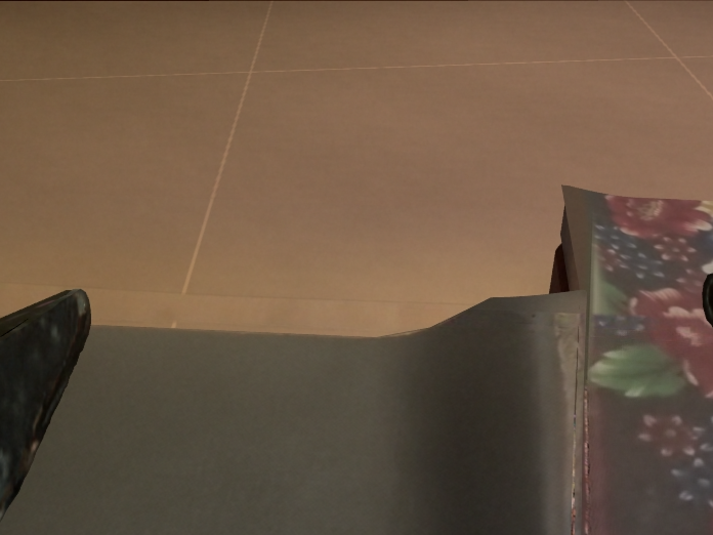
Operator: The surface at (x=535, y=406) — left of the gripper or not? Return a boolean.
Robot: false
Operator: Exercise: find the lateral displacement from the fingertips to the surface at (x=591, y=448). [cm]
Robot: right: 14.0
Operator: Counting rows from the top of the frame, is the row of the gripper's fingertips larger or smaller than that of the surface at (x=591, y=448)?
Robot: smaller
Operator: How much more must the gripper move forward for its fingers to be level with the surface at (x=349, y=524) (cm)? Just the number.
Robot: 22.6
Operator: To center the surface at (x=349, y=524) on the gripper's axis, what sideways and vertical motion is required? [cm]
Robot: left: 0.5; down: 25.7
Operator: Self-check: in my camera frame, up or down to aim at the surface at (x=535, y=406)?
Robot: down
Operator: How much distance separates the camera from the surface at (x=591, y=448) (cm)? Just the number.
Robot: 45.6
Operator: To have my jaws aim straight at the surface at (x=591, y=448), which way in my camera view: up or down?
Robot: down
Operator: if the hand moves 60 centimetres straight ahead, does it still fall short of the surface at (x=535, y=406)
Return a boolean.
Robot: false
